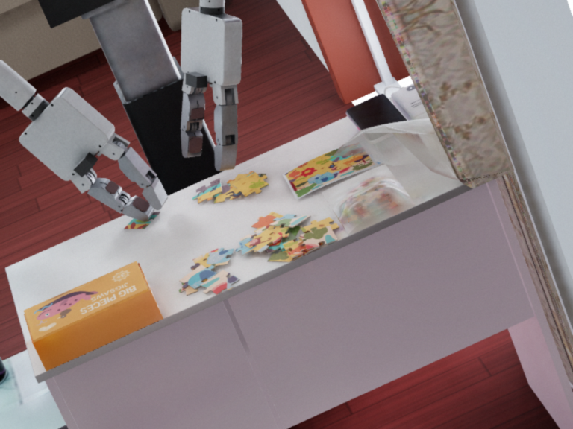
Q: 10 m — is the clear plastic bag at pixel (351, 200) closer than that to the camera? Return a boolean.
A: true
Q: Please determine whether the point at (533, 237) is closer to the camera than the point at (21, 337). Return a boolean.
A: true
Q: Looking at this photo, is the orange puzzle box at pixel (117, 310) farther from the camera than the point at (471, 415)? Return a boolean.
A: false
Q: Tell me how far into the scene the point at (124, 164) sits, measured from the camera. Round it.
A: roughly 4.4 m
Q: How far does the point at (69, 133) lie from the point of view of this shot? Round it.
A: roughly 4.4 m
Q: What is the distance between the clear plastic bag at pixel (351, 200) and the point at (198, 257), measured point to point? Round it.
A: roughly 0.3 m
